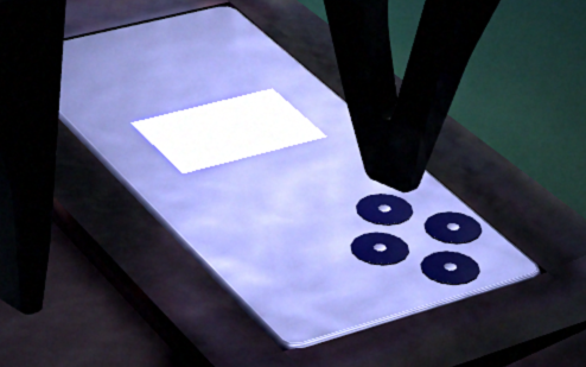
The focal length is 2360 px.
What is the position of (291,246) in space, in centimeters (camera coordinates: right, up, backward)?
(0.0, -1.6, -58.6)

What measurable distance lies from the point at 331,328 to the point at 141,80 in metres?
0.127

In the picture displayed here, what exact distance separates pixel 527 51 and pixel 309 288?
183 mm

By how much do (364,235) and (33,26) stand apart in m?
0.213

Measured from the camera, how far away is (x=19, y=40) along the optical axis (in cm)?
39.1

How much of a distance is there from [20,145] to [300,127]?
9.26 inches

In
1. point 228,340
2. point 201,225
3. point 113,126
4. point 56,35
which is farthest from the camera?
point 113,126

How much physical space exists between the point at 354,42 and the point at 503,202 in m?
0.136

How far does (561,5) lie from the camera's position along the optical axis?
0.755 m

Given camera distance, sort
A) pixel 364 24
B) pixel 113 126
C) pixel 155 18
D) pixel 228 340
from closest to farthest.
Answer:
pixel 364 24
pixel 228 340
pixel 113 126
pixel 155 18

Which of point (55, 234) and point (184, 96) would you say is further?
point (184, 96)

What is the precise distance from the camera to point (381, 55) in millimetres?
486

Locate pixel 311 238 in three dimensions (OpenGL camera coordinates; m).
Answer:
(0.005, -0.014, -0.589)

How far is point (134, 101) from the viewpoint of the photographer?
2.111 feet

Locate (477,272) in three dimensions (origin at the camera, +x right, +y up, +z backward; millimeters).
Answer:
(45, -22, -579)

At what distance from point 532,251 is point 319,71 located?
103mm

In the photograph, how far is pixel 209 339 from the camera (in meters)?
0.551

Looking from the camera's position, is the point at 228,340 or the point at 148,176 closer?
the point at 228,340

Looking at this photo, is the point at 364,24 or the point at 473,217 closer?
the point at 364,24

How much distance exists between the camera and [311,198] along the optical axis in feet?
1.985

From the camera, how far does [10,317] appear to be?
0.568m

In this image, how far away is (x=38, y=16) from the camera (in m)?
0.390

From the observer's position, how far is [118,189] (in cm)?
60.6
